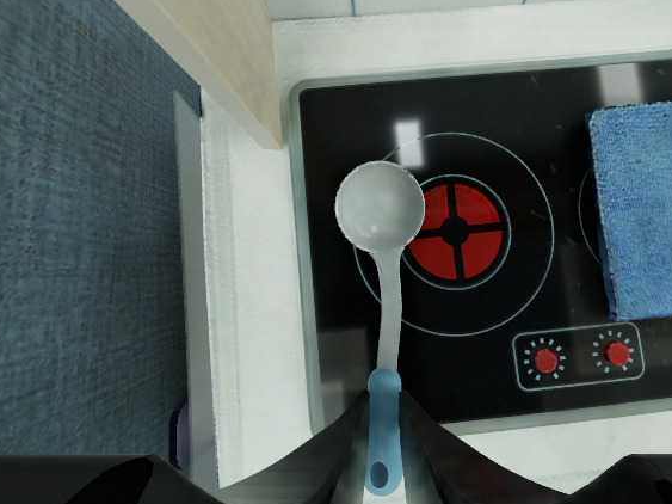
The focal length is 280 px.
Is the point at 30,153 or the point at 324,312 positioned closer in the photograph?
the point at 324,312

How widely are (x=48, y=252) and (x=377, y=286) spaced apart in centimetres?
17.3

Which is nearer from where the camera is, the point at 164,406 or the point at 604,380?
the point at 604,380

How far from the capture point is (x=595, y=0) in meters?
0.130

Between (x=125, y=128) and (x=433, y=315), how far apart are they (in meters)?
0.250

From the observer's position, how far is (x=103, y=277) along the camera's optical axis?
0.664 feet

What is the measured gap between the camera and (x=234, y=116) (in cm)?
12.5

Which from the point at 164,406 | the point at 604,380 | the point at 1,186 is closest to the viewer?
the point at 604,380

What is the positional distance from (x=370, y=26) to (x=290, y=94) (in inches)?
2.42

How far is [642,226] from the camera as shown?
0.112m

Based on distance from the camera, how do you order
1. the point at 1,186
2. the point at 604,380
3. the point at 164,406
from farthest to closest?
the point at 164,406, the point at 1,186, the point at 604,380

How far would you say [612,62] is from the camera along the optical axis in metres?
0.123

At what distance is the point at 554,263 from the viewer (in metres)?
0.126

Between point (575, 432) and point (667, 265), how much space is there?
9.8cm

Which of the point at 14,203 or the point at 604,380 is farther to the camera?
the point at 14,203

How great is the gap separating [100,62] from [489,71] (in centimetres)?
25.1

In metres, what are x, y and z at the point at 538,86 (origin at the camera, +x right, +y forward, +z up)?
(0.114, 0.130, 0.091)

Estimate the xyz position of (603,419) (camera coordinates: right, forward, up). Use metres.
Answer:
(0.142, 0.122, -0.088)

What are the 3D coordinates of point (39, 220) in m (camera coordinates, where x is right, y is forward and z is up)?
(-0.146, 0.173, 0.017)

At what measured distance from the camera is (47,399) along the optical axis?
169 millimetres

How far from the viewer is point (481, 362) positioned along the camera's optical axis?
13.0 centimetres

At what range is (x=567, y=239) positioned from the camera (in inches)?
4.91
